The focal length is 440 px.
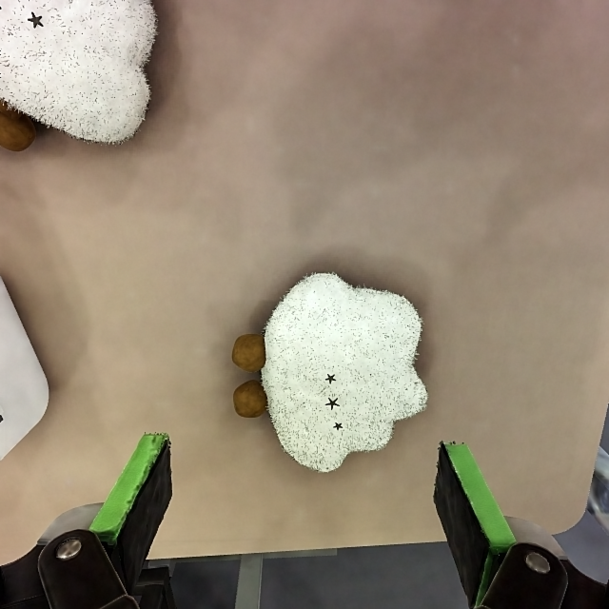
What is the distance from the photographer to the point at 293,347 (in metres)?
0.203

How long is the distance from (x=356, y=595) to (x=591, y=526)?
0.820 meters

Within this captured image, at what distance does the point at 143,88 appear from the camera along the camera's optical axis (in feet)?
0.561

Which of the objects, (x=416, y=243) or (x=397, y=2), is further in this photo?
(x=416, y=243)

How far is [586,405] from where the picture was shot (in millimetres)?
254

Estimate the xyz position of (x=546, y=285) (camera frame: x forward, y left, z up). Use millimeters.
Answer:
(228, -126, 10)

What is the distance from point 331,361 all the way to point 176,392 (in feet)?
0.317

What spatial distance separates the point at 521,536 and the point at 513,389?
6.16 inches

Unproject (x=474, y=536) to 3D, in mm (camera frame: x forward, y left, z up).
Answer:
(106, -41, -56)

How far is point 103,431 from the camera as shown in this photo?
25.1 centimetres

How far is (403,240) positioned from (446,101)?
6.4cm

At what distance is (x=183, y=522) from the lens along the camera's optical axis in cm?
27.5

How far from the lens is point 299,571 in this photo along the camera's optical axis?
148.7 centimetres

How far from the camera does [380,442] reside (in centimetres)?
22.5

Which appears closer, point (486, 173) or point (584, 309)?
point (486, 173)

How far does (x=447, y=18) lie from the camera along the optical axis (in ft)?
0.610
